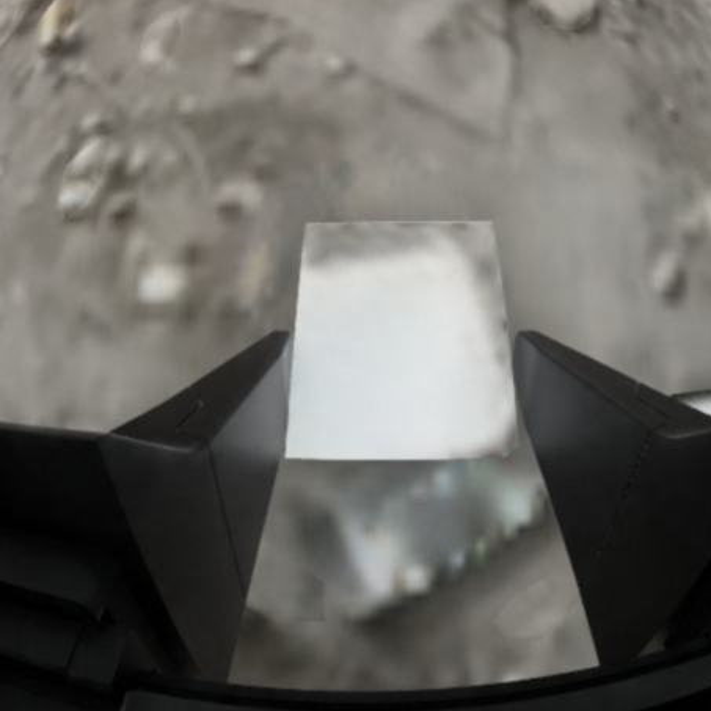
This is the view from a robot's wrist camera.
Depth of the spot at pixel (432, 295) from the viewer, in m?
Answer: 0.108 meters.
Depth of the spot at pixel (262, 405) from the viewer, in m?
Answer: 0.085 meters.
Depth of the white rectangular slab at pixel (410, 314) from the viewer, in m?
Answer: 0.107 meters.
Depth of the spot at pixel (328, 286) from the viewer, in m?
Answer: 0.108 meters.
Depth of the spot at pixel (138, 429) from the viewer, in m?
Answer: 0.064 meters.
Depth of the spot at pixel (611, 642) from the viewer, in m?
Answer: 0.068 meters.
